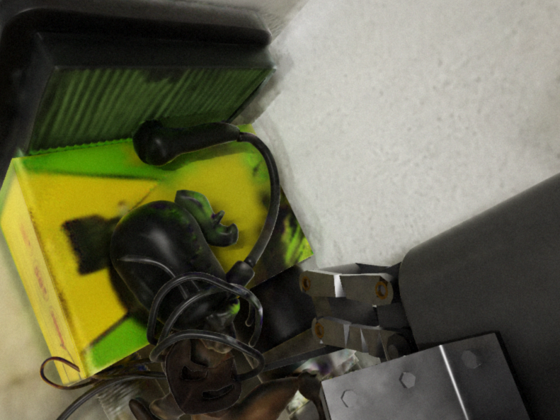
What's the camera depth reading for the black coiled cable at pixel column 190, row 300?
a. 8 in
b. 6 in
a
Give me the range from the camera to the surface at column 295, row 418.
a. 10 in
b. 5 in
a
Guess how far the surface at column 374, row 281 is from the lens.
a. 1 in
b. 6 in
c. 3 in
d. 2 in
b
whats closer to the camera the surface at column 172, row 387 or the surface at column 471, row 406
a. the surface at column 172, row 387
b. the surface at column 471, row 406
b
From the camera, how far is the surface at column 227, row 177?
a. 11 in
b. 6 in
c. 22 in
a
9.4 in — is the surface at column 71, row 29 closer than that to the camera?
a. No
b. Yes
b
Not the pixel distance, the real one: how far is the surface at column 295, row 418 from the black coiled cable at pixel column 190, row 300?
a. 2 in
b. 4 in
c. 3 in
b
